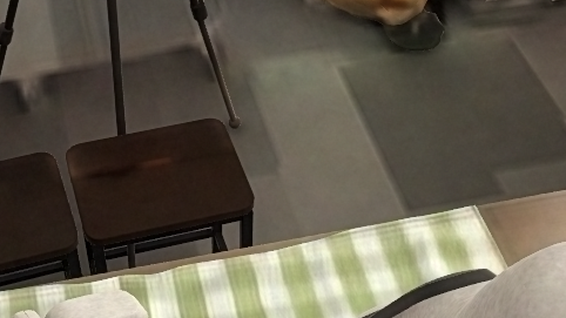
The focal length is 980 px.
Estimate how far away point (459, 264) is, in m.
1.23
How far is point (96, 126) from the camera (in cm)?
253.7
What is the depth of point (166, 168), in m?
1.78
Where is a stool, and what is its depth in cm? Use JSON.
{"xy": [188, 189], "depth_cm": 174.5}
